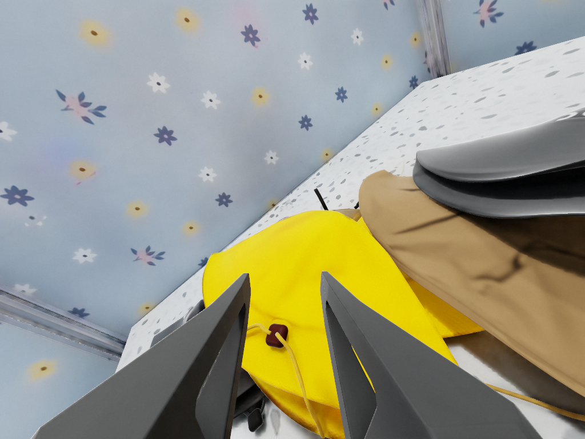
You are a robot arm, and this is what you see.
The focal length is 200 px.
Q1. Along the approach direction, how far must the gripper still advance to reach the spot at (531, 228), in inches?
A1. 1.8 inches

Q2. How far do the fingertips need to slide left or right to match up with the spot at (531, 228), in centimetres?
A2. 18.8 centimetres right

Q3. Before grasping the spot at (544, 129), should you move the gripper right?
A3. yes

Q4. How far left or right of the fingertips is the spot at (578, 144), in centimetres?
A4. 23.2 centimetres right

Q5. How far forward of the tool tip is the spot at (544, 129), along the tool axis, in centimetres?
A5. 11.9 centimetres

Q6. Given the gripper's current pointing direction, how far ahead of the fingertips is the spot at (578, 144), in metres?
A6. 0.076 metres

